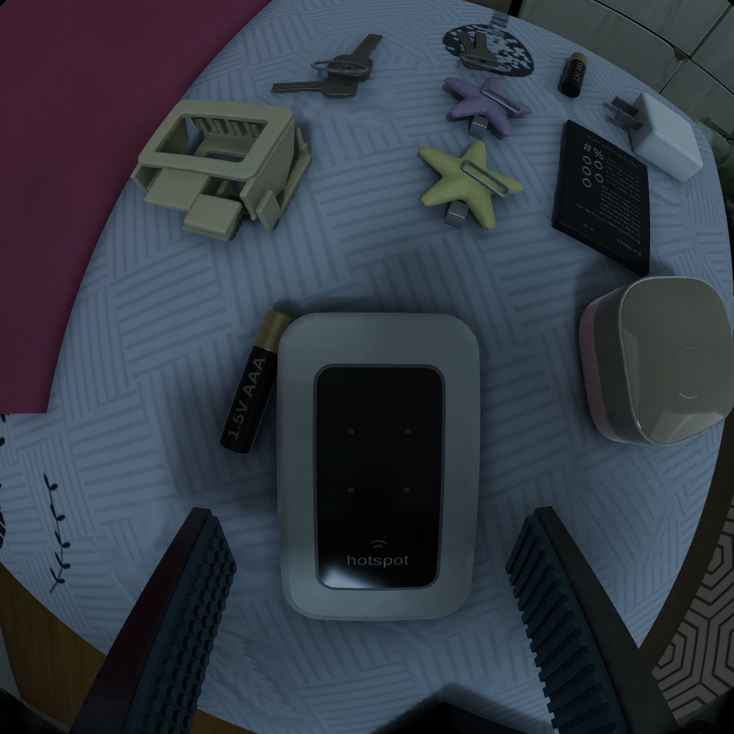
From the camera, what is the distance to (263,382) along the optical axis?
9.9 cm

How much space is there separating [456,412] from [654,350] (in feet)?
0.216

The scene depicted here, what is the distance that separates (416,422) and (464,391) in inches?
0.61

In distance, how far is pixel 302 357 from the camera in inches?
3.71

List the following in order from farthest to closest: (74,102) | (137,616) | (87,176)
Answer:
(87,176) > (74,102) > (137,616)

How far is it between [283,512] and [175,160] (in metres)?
0.113

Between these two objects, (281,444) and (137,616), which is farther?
(281,444)

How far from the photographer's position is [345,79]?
0.120 meters

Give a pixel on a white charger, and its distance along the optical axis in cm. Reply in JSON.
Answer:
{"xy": [650, 142], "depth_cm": 10.7}

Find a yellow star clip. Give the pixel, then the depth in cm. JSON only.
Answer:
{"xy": [466, 189], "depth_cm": 10.4}

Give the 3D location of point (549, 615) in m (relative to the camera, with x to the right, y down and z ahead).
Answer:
(0.040, 0.054, 0.057)

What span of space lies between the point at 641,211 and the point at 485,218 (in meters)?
0.084

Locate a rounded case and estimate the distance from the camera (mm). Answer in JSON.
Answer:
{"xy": [646, 367], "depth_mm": 82}

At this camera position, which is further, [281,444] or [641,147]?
[641,147]

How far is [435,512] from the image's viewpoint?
90mm

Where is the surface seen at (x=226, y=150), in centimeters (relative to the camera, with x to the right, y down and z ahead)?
(-5.6, -8.6, 11.4)

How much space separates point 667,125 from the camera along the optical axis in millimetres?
101

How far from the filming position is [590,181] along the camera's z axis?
11.1cm

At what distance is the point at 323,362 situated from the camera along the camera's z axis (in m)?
0.094

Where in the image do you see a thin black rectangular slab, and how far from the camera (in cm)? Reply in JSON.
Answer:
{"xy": [597, 188], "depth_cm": 11.1}

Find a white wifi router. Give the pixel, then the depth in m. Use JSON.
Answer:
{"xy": [383, 413], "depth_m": 0.093}

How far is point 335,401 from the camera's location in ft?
0.305
